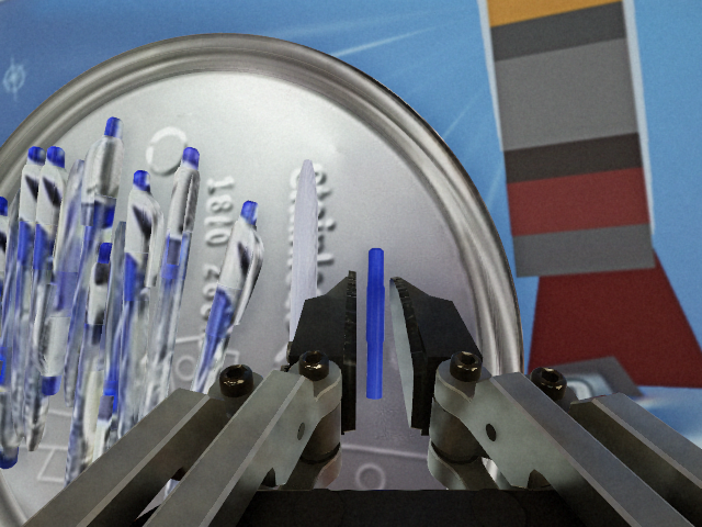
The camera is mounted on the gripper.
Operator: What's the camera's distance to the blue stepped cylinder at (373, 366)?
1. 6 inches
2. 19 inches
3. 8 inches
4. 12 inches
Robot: 1
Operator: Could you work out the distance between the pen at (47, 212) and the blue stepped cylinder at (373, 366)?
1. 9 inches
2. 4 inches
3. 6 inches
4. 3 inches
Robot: 3
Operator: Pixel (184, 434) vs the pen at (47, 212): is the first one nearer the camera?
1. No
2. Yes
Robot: 2
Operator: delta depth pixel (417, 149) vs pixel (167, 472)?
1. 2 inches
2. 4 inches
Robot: 2
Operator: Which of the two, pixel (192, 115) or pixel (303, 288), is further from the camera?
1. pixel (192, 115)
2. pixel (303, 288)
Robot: 1
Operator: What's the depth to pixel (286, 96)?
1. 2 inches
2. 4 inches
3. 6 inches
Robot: 3
